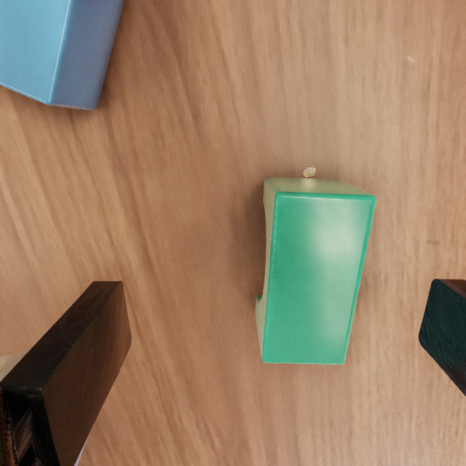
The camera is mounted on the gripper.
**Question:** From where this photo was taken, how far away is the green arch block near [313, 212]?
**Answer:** 0.087 m

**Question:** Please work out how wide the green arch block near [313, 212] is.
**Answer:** 0.029 m

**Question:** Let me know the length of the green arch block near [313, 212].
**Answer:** 0.062 m

